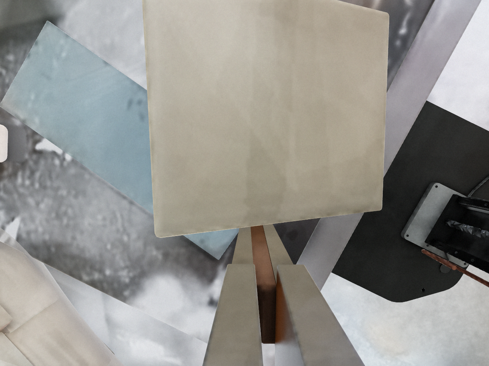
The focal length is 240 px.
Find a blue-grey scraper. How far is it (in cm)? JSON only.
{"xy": [93, 121], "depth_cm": 17.4}
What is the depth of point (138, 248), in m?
0.185
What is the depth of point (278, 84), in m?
0.073
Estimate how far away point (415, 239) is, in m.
0.646
